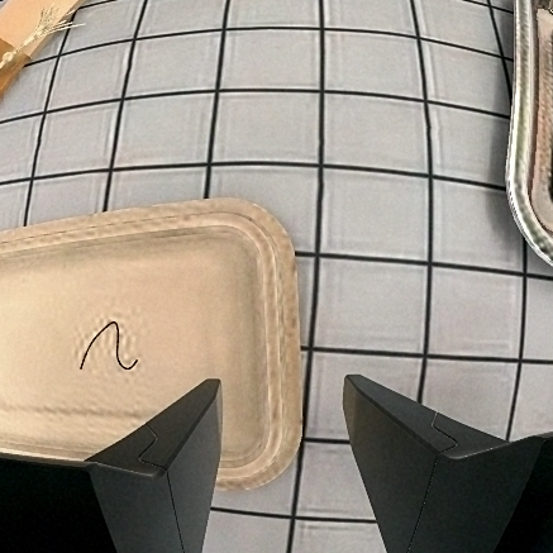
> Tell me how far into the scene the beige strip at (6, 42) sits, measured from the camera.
179 mm
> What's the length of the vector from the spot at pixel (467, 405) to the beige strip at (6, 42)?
322 mm
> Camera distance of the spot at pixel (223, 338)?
149 mm
